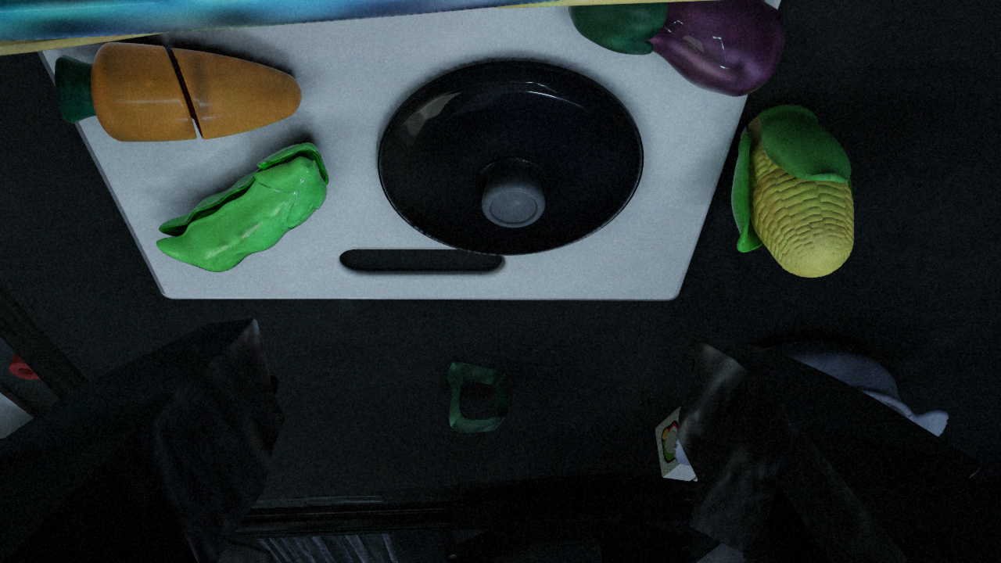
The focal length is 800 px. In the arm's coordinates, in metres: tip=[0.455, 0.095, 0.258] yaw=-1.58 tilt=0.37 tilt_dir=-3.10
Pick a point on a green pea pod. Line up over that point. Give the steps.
Green pea pod: pixel (263, 214)
Going straight down, the gripper lands: above the picture
Gap right in the picture ≈ -0.093 m
Gap up in the picture ≈ -0.155 m
Picture right, in the arm's axes = (cos(yaw), sin(yaw)) = (cos(-1.58), sin(-1.58)) = (-0.009, -1.000)
Picture up, in the arm's axes = (-sin(yaw), cos(yaw)) = (1.000, -0.009)
Move = gap right × picture right + gap up × picture up = -0.093 × (-0.009, -1.000) + (-0.155) × (1.000, -0.009) = (-0.154, 0.094) m
Target = tip + move = (0.455, 0.095) + (-0.154, 0.094) = (0.301, 0.189) m
Length of the move = √((-0.154)² + 0.094²) = 0.180 m
Lined up to begin with (within 0.02 m)? 0.180 ≥ 0.02, so no
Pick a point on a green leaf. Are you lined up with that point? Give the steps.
Green leaf: pixel (808, 142)
Going straight down, the gripper lands: above the picture
Gap right in the picture ≈ 0.125 m
Gap up in the picture ≈ -0.119 m
Picture right, in the arm's axes = (cos(yaw), sin(yaw)) = (cos(-1.58), sin(-1.58)) = (-0.009, -1.000)
Picture up, in the arm's axes = (-sin(yaw), cos(yaw)) = (1.000, -0.009)
Move = gap right × picture right + gap up × picture up = 0.125 × (-0.009, -1.000) + (-0.119) × (1.000, -0.009) = (-0.120, -0.124) m
Target = tip + move = (0.455, 0.095) + (-0.120, -0.124) = (0.335, -0.029) m
Length of the move = √((-0.120)² + (-0.124)²) = 0.173 m
Lined up (within 0.02 m)? 0.173 ≥ 0.02, so no
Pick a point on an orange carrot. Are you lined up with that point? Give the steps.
Orange carrot: pixel (142, 75)
Going straight down, the gripper lands: above the picture
Gap right in the picture ≈ -0.119 m
Gap up in the picture ≈ -0.086 m
Picture right, in the arm's axes = (cos(yaw), sin(yaw)) = (cos(-1.58), sin(-1.58)) = (-0.009, -1.000)
Picture up, in the arm's axes = (-sin(yaw), cos(yaw)) = (1.000, -0.009)
Move = gap right × picture right + gap up × picture up = -0.119 × (-0.009, -1.000) + (-0.086) × (1.000, -0.009) = (-0.085, 0.120) m
Target = tip + move = (0.455, 0.095) + (-0.085, 0.120) = (0.370, 0.215) m
Length of the move = √((-0.085)² + 0.120²) = 0.147 m
Lined up (within 0.02 m)? 0.147 ≥ 0.02, so no
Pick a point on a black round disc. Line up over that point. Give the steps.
Black round disc: pixel (480, 138)
Going straight down, the gripper lands: above the picture
Gap right in the picture ≈ -0.002 m
Gap up in the picture ≈ -0.131 m
Picture right, in the arm's axes = (cos(yaw), sin(yaw)) = (cos(-1.58), sin(-1.58)) = (-0.009, -1.000)
Picture up, in the arm's axes = (-sin(yaw), cos(yaw)) = (1.000, -0.009)
Move = gap right × picture right + gap up × picture up = -0.002 × (-0.009, -1.000) + (-0.131) × (1.000, -0.009) = (-0.131, 0.003) m
Target = tip + move = (0.455, 0.095) + (-0.131, 0.003) = (0.324, 0.098) m
Length of the move = √((-0.131)² + 0.003²) = 0.131 m
Lined up to begin with (within 0.02 m)? 0.131 ≥ 0.02, so no
